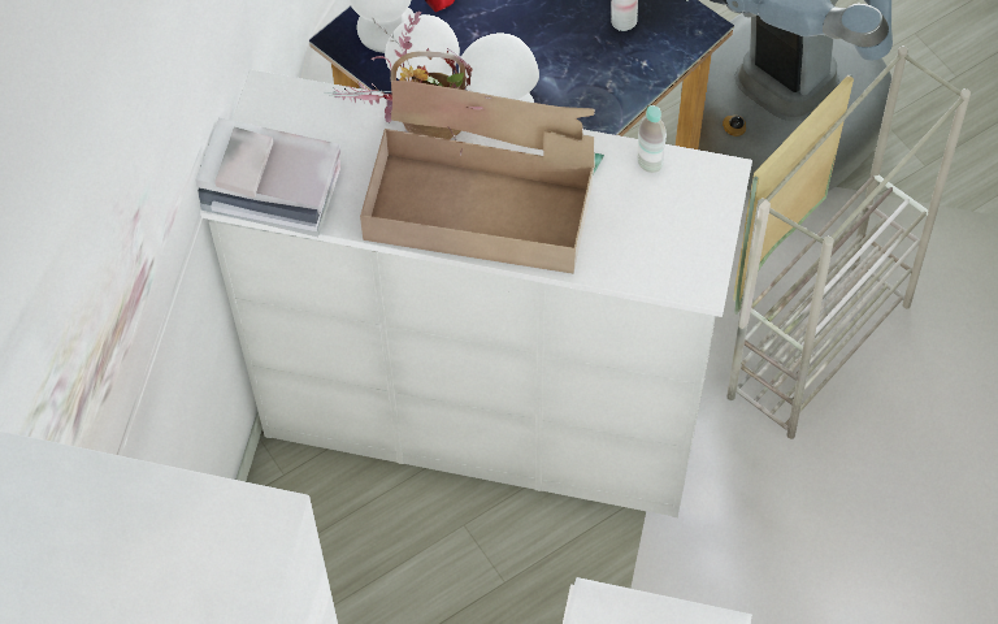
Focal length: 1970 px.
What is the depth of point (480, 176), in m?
4.507
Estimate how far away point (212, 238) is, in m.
4.621
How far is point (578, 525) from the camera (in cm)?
533.5
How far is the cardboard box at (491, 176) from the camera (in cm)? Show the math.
Real size ≈ 49.4 cm
Edge pixels: (376, 158), (591, 192)
Size in pixels = √((591 - 376)² + (192 - 158)²) = 218 px
Depth = focal length × real size / size in pixels = 1970 × 49.4 / 218 = 446.4 cm
